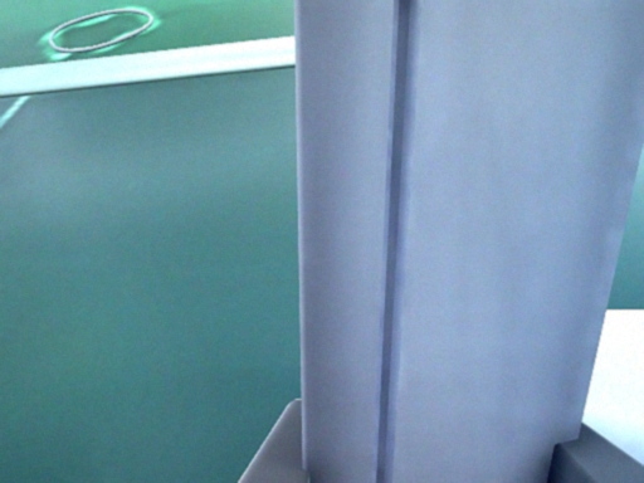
What's the depth to the spot at pixel [374, 376]? Answer: 7.0 cm
Given the spot at pixel [391, 354] and the spot at pixel [281, 44], return the one farther from the camera. Answer: The spot at pixel [281, 44]
how far away is the spot at pixel [593, 482] from the camera in this shot Answer: 6.6 cm
Now find how far the spot at pixel [501, 185] is from the spot at pixel [593, 482]. Answer: 2.8 cm
How far is the spot at pixel [545, 16] away from the spot at pixel [281, 44]? Answer: 41.1 cm
Could you work out the distance between the spot at pixel [517, 99] and the spot at pixel [391, 354]? Answer: 2.6 cm
how far away is the spot at pixel [545, 16] from the camera in this shot Answer: 5.4 cm
Find the depth of the spot at pixel [517, 99]. Answer: 5.7 cm
